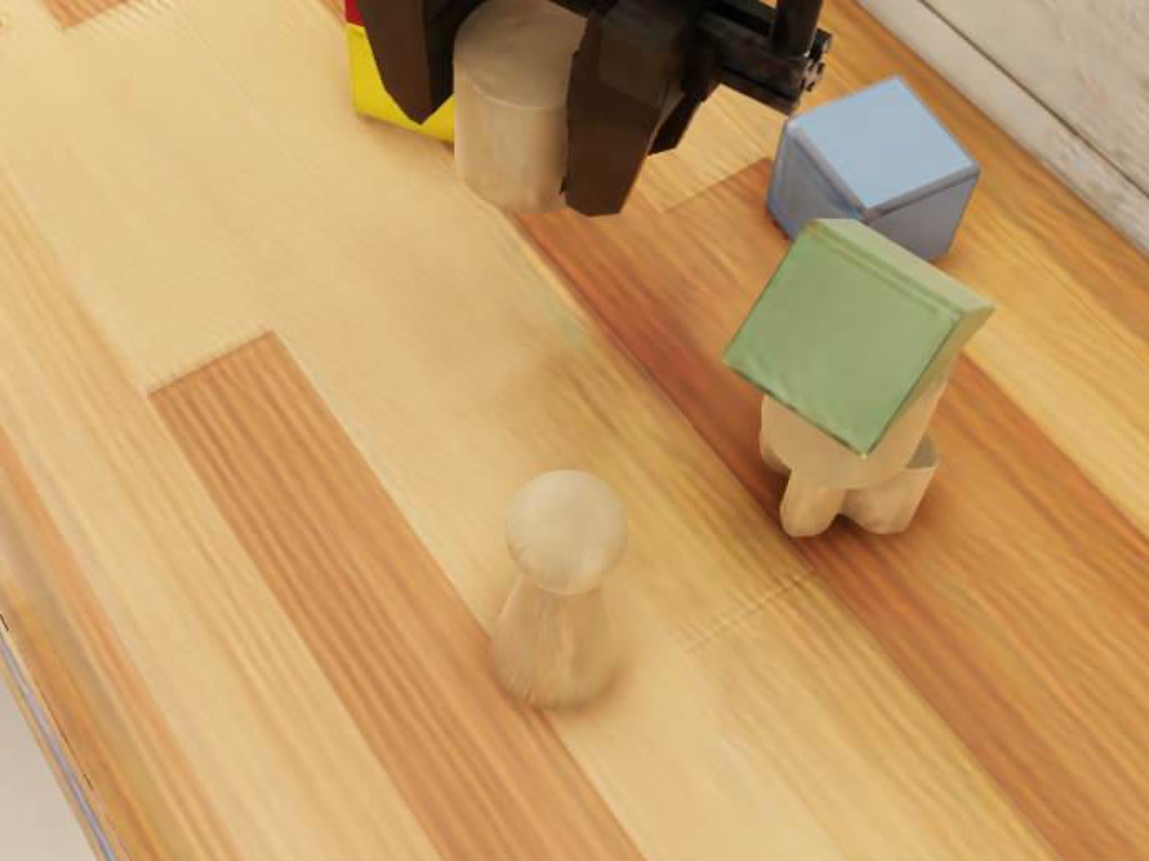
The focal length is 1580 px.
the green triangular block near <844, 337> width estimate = 3.1 centimeters
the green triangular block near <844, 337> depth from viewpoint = 25.5 centimeters
